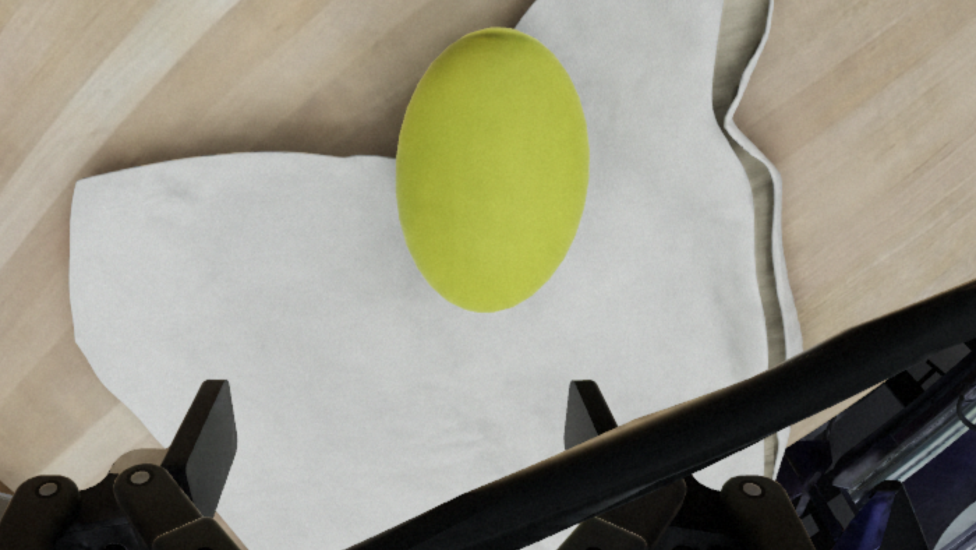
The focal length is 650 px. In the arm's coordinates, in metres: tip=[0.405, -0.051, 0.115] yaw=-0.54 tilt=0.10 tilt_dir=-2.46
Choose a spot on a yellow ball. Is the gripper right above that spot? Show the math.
Yellow ball: pixel (504, 218)
Where the gripper would land: (412, 218)
Offset right in the picture ≈ 0.031 m
Offset up in the picture ≈ 0.028 m
Picture right, in the arm's axes = (cos(yaw), sin(yaw)) = (cos(-0.54), sin(-0.54)) = (0.858, -0.514)
Picture up, in the arm's axes = (-sin(yaw), cos(yaw)) = (0.514, 0.858)
Move = offset right · picture right + offset up · picture up = 0.031 · (0.858, -0.514) + 0.028 · (0.514, 0.858) = (0.041, 0.008) m
Goal = tip + move = (0.405, -0.051) + (0.041, 0.008) = (0.446, -0.043) m
Length of the move = √(0.041² + 0.008²) = 0.042 m
Lined up (within 0.02 m)? 0.042 ≥ 0.02, so no
